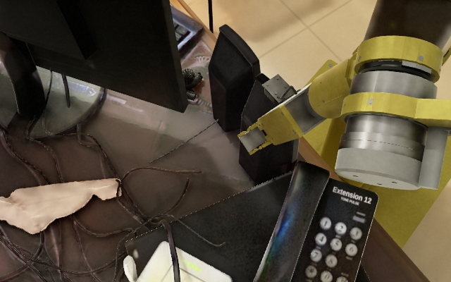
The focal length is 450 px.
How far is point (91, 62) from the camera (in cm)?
75.6
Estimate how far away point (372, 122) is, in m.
0.32
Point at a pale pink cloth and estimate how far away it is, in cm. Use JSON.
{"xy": [32, 201], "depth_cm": 79.7}
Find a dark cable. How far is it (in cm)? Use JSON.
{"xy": [78, 127], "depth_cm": 87.2}
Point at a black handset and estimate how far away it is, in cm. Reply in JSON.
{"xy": [287, 236], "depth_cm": 60.2}
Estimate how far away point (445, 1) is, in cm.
61.5
